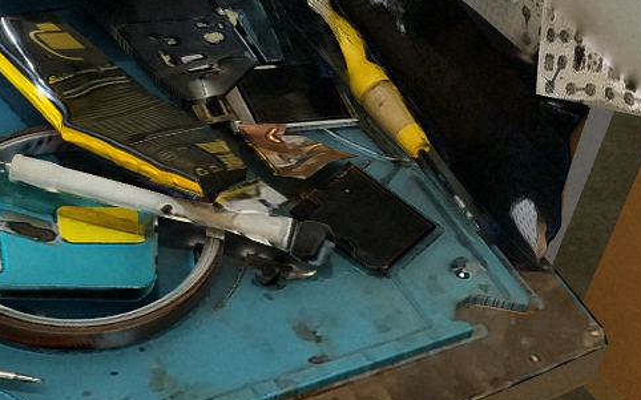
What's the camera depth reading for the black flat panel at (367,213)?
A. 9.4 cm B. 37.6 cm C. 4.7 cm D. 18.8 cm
B. 37.6 cm
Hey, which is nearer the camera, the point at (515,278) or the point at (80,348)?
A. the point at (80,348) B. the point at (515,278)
A. the point at (80,348)
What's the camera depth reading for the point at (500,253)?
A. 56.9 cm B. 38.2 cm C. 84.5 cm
B. 38.2 cm
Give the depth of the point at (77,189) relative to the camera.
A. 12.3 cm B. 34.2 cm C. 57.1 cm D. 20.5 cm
B. 34.2 cm
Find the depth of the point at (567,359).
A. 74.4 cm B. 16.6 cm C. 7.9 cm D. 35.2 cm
D. 35.2 cm
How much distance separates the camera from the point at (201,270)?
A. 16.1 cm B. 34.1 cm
B. 34.1 cm
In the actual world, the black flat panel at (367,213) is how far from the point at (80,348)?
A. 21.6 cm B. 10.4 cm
B. 10.4 cm
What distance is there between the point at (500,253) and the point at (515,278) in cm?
1.2 cm
